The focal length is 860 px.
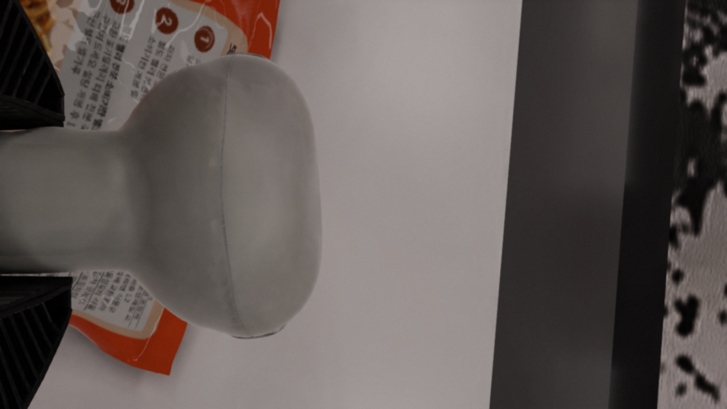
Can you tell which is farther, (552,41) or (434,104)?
(552,41)

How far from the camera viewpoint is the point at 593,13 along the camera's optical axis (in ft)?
4.958

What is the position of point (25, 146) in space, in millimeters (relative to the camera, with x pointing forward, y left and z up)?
(165, 65, 11)

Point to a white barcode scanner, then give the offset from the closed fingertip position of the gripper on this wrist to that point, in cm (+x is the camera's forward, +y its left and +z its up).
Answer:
(130,206), offset (-1.8, -3.1, -0.1)

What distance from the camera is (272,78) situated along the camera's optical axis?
187mm

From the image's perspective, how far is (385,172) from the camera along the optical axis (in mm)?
413

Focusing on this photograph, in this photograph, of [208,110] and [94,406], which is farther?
[94,406]

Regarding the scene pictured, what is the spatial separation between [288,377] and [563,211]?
1154mm

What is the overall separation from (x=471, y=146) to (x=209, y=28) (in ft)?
0.536

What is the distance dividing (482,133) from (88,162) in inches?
11.74

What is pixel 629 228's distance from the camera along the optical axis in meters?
1.556

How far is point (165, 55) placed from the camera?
31.1cm

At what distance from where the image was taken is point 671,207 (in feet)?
5.286

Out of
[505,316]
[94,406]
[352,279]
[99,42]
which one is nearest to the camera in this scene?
[99,42]

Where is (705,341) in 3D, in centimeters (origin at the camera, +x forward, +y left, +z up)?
(165.9, -66.0, -26.4)

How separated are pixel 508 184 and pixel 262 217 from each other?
1278 mm

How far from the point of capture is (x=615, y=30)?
153.9 cm

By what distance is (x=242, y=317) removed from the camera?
0.589ft
